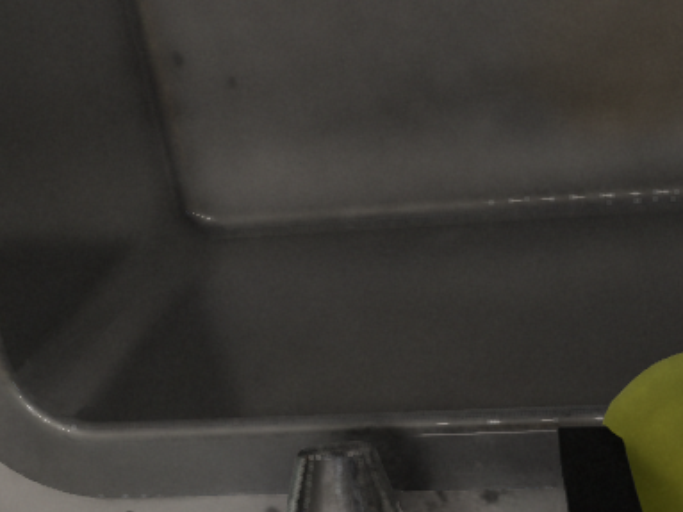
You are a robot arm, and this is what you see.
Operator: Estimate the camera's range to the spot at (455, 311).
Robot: 0.292 m.
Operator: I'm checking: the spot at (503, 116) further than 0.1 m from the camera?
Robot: Yep.
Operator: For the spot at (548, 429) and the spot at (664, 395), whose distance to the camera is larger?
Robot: The spot at (548, 429).
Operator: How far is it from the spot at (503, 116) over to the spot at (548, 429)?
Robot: 0.078 m.
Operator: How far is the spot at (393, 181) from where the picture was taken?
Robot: 0.325 m.
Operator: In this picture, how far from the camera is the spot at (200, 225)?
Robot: 0.339 m.
